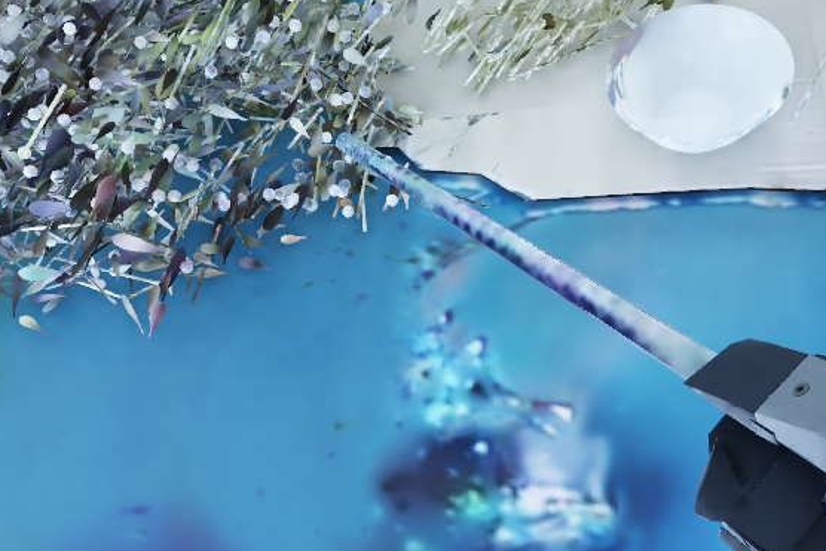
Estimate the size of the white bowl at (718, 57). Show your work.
Real size ≈ 11.6 cm
Opposite edges: (627, 123), (773, 25)
Size in the image = √((773 − 627)² + (123 − 25)²) = 176 px
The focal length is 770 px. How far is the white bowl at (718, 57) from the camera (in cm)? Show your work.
Distance = focal length × real size ÷ size in the image = 770 × 11.6 ÷ 176 = 50.8 cm
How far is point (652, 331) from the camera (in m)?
0.239
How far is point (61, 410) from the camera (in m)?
0.613
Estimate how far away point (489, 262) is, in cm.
56.5
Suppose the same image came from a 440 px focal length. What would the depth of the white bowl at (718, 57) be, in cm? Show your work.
Distance = focal length × real size ÷ size in the image = 440 × 11.6 ÷ 176 = 29.0 cm
